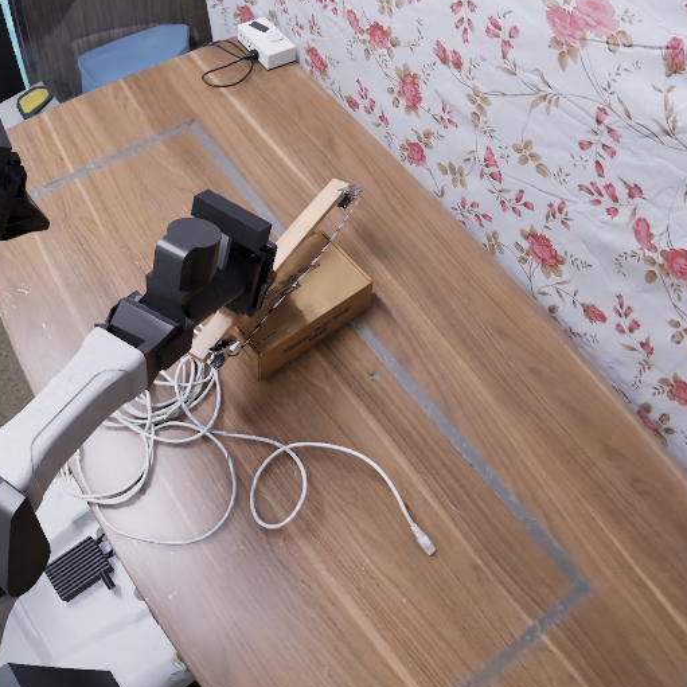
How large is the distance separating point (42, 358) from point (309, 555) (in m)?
0.48

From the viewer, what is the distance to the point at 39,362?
0.88 metres

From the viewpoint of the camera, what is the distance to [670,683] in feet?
2.33

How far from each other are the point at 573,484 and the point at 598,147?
464mm

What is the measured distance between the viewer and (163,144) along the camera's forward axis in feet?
3.64

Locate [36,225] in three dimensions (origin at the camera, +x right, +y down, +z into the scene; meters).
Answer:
(-0.394, -0.148, 0.749)

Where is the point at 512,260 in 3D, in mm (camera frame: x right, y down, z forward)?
(275, -136, 1010)

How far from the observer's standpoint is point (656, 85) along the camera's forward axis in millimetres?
624

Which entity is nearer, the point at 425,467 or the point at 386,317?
the point at 425,467

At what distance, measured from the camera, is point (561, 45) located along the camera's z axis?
697mm

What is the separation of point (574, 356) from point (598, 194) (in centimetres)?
27.5

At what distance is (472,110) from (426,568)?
64.9cm

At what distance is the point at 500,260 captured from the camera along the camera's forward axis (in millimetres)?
1039

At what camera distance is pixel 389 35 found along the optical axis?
944 mm

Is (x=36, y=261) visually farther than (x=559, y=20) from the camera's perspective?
Yes

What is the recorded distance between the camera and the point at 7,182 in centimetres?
63.9

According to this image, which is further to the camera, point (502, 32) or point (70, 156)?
point (70, 156)
